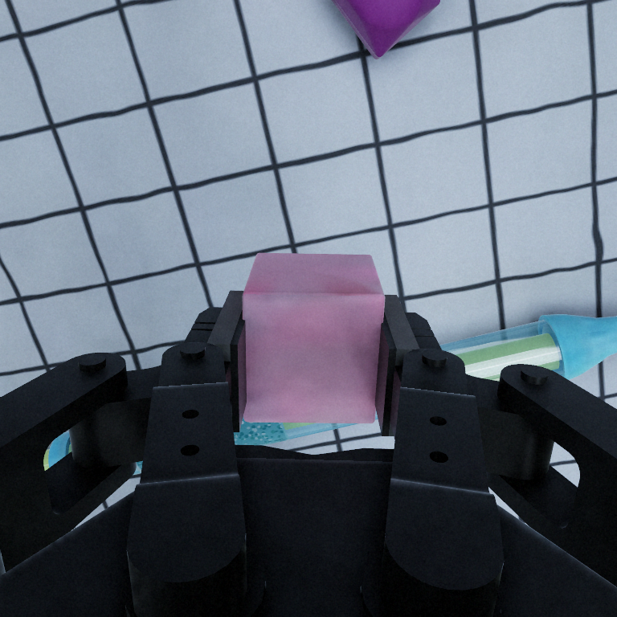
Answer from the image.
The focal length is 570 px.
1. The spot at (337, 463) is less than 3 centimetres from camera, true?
No.
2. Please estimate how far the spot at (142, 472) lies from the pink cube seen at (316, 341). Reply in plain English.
Straight-line distance, the spot at (142, 472) to the pink cube seen at (316, 341): 6.9 centimetres.
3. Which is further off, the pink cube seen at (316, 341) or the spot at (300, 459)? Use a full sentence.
Comparing the spot at (300, 459) and the pink cube seen at (316, 341), the more distant object is the pink cube seen at (316, 341).
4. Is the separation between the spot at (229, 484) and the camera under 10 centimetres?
Yes.
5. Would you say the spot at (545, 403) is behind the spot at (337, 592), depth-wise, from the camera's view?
Yes.
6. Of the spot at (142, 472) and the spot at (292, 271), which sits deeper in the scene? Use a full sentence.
From the camera's viewpoint, the farther of the spot at (142, 472) and the spot at (292, 271) is the spot at (292, 271).
